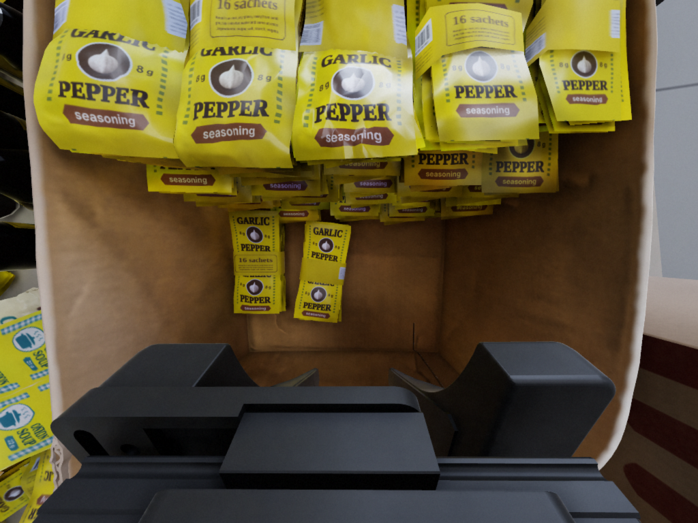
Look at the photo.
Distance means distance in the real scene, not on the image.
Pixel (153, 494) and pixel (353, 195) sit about 250 millimetres from each other.
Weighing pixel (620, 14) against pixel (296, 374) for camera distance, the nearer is pixel (620, 14).
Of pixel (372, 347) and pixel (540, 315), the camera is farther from pixel (372, 347).
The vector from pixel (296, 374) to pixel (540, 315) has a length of 296 millimetres.
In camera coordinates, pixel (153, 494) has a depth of 31 millimetres.
